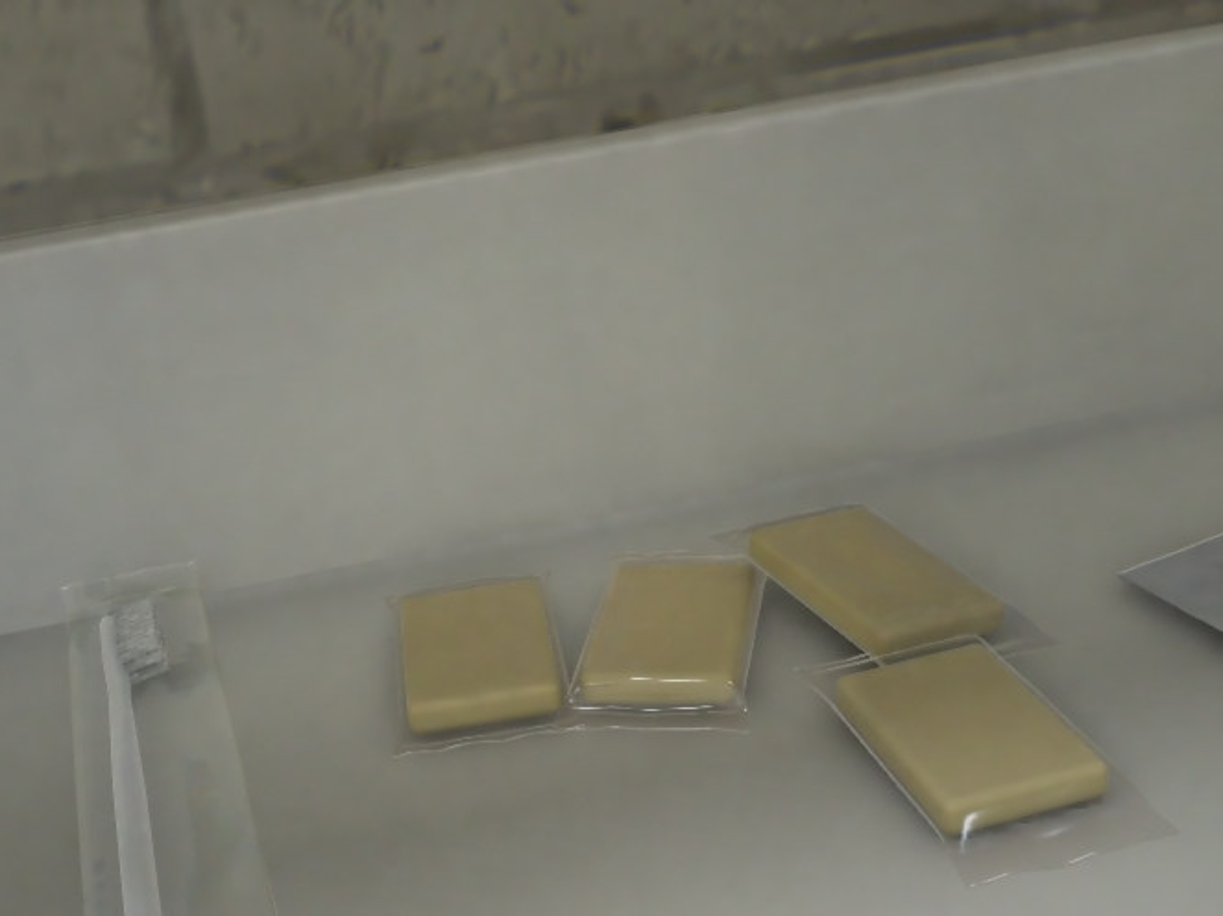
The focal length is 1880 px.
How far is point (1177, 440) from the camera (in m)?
0.49
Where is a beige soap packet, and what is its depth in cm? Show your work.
Location: (466, 636)
Edge pixels: (395, 675), (561, 648)
Span in the image = sqrt((561 - 395)^2 + (675 - 648)^2) = 168 px
Physical span ≈ 3.7 cm
Depth = focal length * physical span / span in the image = 1880 * 3.7 / 168 = 41.4 cm
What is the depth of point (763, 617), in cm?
43.6
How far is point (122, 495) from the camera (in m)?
0.47
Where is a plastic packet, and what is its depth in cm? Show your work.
Location: (684, 650)
Edge pixels: (585, 640), (753, 642)
Span in the image = sqrt((753 - 585)^2 + (642 - 640)^2) = 168 px
Physical span ≈ 3.7 cm
Depth = focal length * physical span / span in the image = 1880 * 3.7 / 168 = 41.4 cm
